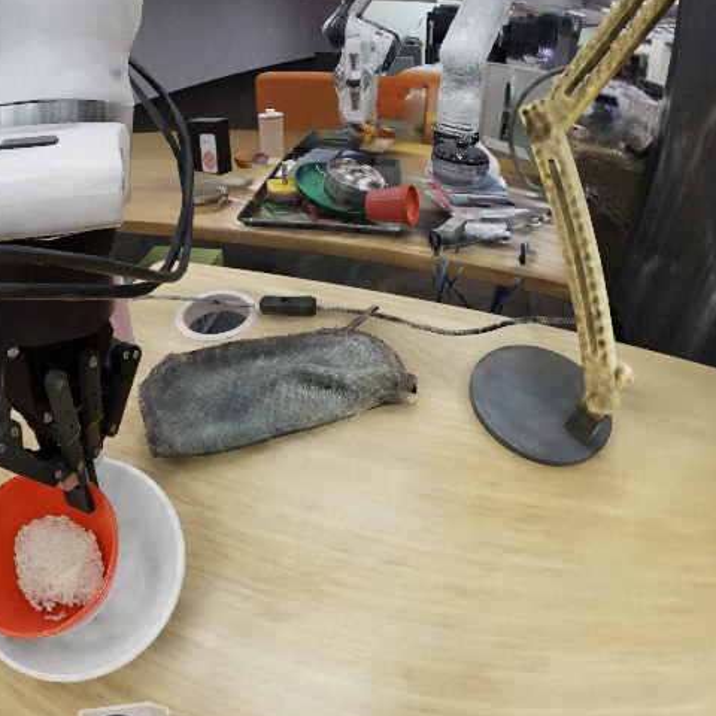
Check if the desk lamp seen at (581, 404) is closer to camera than pixel (52, 39).
Options: Yes | No
No
am i right that pixel (73, 151) is further from camera than the grey cloth seen at (224, 416)
Options: No | Yes
No
Depth of pixel (49, 258) from the viewer?
Options: 8 cm | 15 cm
8 cm
Checking: how far is pixel (367, 518) from my camera right now?
Options: 18 cm | 30 cm
30 cm
Which is nearer to the camera, would you say: pixel (512, 427) or pixel (142, 334)?
Options: pixel (512, 427) | pixel (142, 334)
pixel (512, 427)
